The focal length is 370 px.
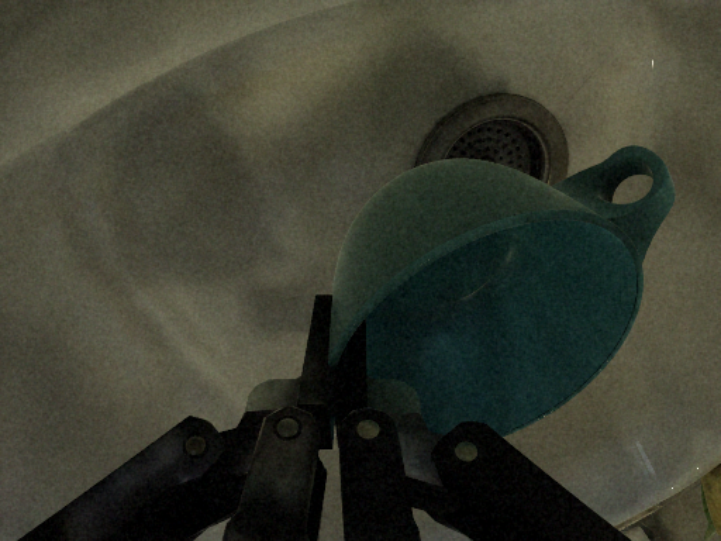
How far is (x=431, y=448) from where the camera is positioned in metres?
0.067

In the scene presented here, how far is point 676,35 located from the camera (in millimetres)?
132

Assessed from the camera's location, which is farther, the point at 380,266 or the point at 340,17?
the point at 340,17

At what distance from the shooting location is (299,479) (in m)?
0.057

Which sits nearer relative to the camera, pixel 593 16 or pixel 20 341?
pixel 20 341

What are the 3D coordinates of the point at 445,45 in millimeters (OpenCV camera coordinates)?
(45, -118, 165)

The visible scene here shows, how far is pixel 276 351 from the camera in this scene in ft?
0.966

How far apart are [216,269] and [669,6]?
332mm

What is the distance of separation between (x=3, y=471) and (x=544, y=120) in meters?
0.343

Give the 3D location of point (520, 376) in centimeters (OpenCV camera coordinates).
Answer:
(6.4, 4.3, 13.5)

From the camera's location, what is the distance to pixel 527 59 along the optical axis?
0.174m

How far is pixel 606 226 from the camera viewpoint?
69 millimetres

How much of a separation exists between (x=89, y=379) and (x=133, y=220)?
100 mm

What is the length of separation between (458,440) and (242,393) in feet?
0.963

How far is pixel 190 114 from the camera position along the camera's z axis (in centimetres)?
16.9

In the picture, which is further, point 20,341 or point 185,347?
point 185,347

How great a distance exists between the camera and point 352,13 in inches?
5.57
